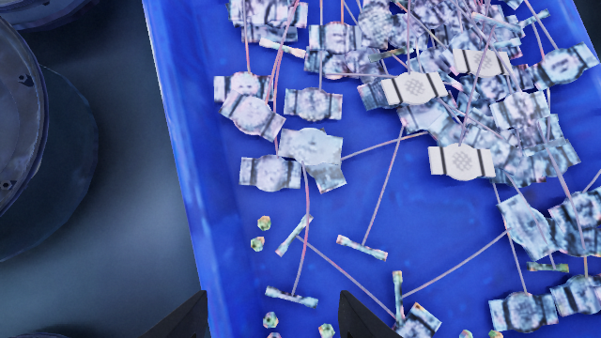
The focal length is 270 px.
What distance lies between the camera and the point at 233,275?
0.150 metres

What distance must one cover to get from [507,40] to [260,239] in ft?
0.713

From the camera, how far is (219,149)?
0.567 ft

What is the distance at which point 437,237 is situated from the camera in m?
0.183

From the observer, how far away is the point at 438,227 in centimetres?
18.4

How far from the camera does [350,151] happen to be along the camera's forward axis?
187 mm

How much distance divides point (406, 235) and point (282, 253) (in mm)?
85

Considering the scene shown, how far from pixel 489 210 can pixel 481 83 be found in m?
0.090

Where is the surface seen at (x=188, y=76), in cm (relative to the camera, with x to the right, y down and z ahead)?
(-7.0, -5.7, 16.5)

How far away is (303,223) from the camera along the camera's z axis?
0.573 feet

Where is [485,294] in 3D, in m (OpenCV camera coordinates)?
(0.124, 0.084, 0.179)

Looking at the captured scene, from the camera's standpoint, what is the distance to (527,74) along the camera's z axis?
0.190 metres

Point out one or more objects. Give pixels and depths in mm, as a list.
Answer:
- wired component (541, 72): 179 mm

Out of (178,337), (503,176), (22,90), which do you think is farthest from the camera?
(503,176)

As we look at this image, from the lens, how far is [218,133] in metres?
0.177

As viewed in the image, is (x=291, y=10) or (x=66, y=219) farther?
(x=291, y=10)

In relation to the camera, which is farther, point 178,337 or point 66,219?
point 66,219

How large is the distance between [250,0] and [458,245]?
0.219 meters
